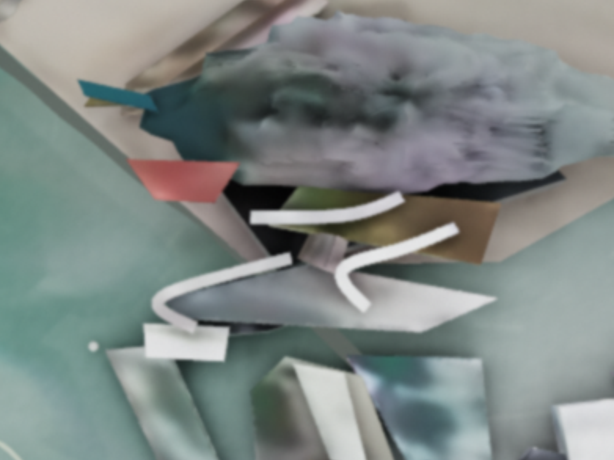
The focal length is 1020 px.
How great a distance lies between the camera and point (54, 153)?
714mm

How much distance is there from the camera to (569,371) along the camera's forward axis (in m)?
0.689

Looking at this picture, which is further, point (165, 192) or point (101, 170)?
point (101, 170)

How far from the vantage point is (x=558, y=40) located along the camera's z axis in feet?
2.371

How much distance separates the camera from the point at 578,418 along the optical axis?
0.657m

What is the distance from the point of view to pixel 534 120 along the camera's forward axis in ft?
2.121

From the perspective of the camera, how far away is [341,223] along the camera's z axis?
652 mm

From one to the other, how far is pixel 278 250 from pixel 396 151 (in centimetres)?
10.1

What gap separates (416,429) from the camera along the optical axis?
663mm

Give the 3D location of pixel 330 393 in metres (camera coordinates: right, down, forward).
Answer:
(0.015, 0.104, 0.657)

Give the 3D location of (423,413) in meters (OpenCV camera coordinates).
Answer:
(0.075, 0.118, 0.664)

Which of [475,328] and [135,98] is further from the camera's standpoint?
[475,328]

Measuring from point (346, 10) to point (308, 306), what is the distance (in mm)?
221

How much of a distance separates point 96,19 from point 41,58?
4.9 cm

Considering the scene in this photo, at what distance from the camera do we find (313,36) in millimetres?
662

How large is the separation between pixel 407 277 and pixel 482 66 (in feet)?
0.497

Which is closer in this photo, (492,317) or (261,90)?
(261,90)
